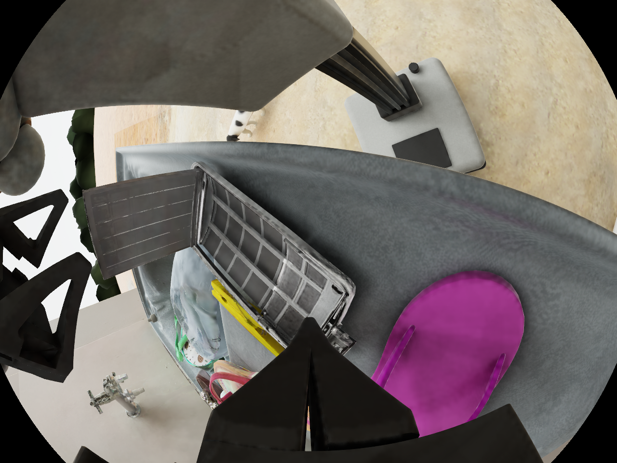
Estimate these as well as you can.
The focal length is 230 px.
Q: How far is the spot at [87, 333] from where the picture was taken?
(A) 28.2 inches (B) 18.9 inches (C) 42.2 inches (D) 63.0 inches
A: B
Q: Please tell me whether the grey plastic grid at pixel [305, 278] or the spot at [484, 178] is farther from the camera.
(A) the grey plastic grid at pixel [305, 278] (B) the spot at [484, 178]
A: B
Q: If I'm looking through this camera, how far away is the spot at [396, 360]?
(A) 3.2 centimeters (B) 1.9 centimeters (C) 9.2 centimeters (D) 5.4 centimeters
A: C
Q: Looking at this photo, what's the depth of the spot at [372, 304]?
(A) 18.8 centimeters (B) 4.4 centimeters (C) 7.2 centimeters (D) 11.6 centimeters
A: D
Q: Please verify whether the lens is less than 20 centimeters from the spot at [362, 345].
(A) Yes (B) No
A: A
